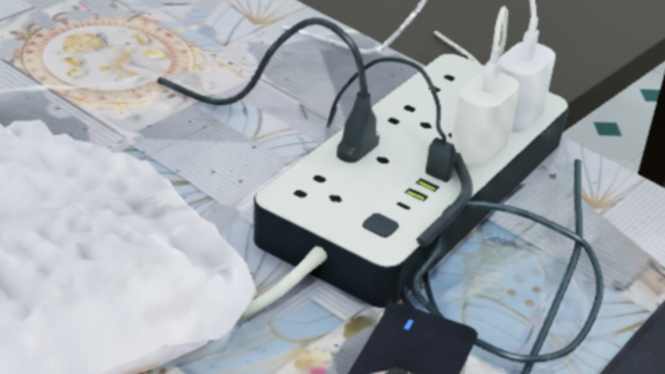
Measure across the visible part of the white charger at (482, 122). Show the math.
True size: about 7.3 cm
Edges: (474, 165), (496, 48)
Size in pixels = sqrt((496 - 474)^2 + (165 - 48)^2) = 119 px
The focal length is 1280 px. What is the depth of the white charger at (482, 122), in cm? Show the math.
Depth = focal length * true size / size in pixels = 1280 * 7.3 / 119 = 78.5 cm
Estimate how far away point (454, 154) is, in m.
0.752
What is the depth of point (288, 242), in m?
0.725
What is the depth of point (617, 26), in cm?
101.3
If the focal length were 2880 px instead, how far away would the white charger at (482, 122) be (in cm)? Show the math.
Depth = focal length * true size / size in pixels = 2880 * 7.3 / 119 = 176.7 cm
